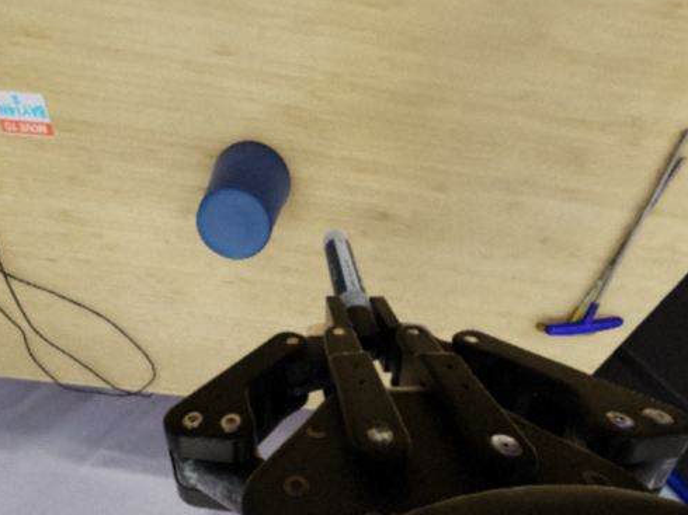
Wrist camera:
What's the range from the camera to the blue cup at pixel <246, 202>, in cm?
Looks like 25.0 centimetres.
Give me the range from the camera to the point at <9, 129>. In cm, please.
About 29.9 centimetres from the camera.
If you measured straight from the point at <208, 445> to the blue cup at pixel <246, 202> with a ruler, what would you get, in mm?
205 millimetres or so.
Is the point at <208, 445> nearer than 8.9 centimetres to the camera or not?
yes
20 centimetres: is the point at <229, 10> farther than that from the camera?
yes
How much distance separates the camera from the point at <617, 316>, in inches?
Estimated at 20.2 inches.
